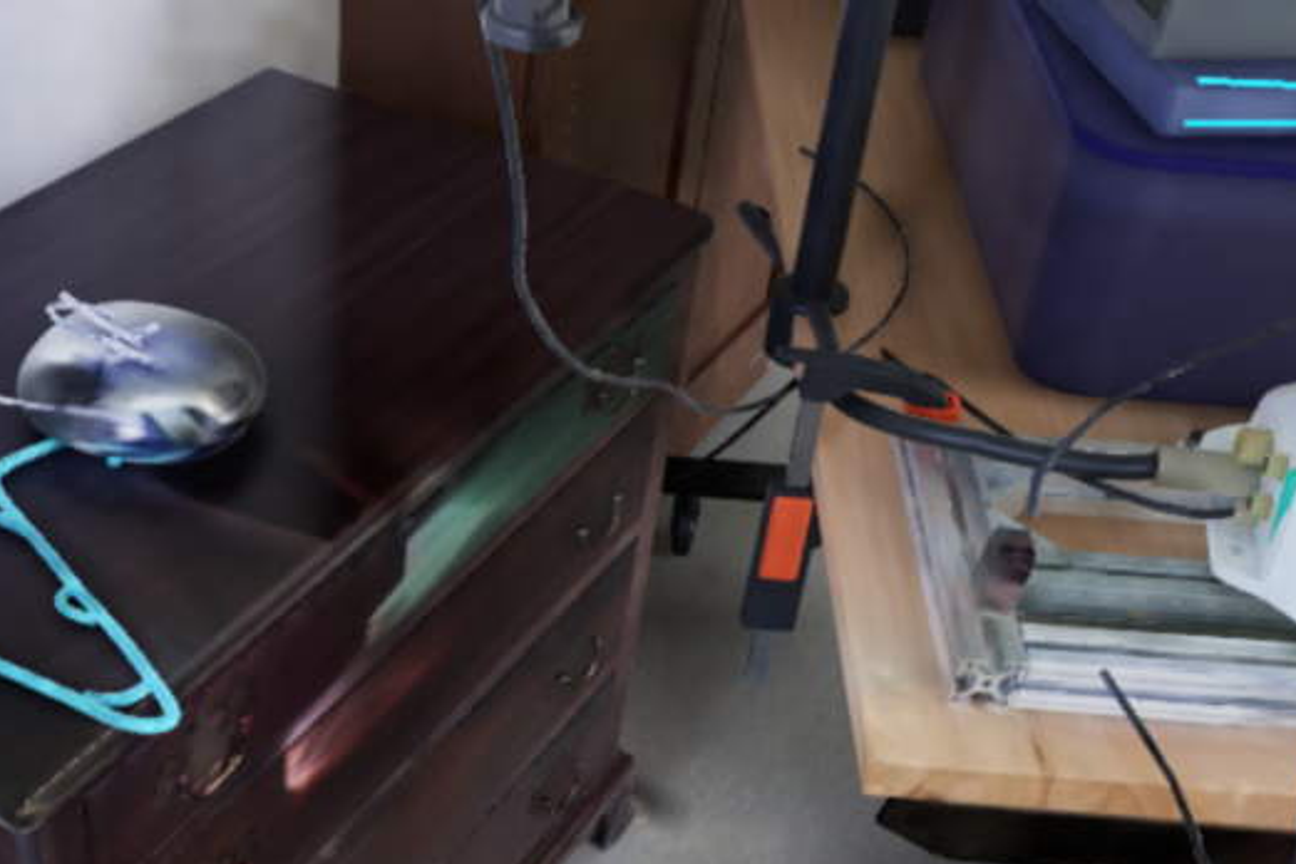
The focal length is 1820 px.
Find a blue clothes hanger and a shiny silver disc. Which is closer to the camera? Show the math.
Blue clothes hanger: pixel (88, 706), depth ≈ 104.3 cm
Shiny silver disc: pixel (108, 403), depth ≈ 121.7 cm
Comparison: 104.3 < 121.7
Answer: blue clothes hanger
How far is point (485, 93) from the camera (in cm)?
177.7
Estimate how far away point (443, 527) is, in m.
1.340
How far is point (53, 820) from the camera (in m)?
1.037
